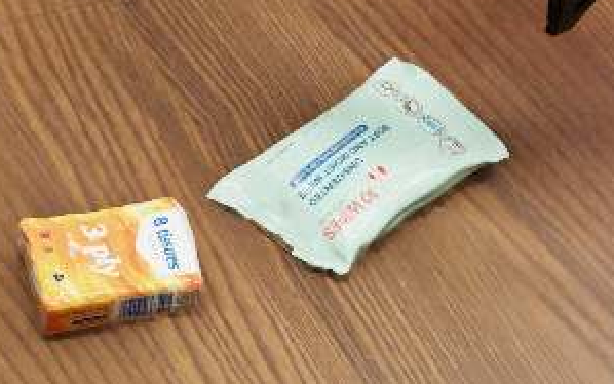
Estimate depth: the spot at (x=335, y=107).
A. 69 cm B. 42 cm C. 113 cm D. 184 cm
C.
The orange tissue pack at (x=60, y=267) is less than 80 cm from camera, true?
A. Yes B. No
B.
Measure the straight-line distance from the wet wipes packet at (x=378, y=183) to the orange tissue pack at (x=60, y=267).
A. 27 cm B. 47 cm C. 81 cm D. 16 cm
D.
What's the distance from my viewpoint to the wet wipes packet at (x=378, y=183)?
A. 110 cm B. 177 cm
A.
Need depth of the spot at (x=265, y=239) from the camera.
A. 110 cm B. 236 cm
A.
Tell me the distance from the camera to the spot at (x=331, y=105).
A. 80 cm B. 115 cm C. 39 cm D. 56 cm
B.
